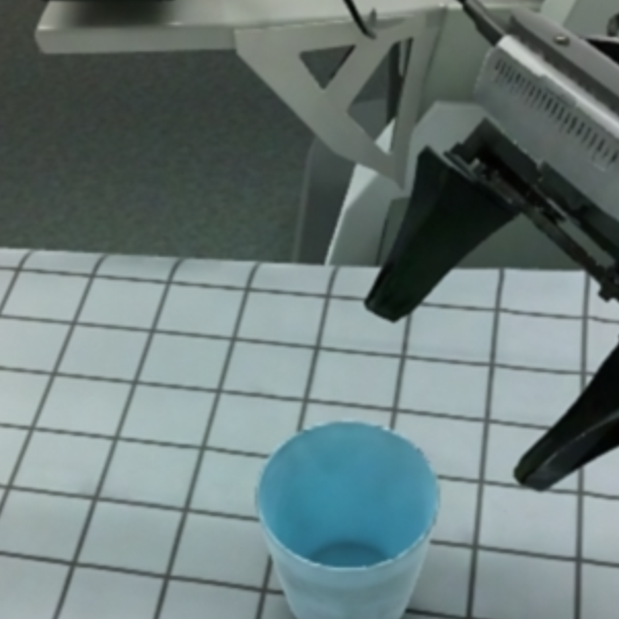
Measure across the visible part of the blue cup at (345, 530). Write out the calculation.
Physical size ≈ 7.2 cm
Edge pixels: (271, 555), (439, 499)
Size in pixels = √((439 − 271)² + (555 − 499)²) = 177 px
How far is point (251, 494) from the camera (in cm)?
56.1
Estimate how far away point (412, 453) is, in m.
0.471
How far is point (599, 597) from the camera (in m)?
0.508
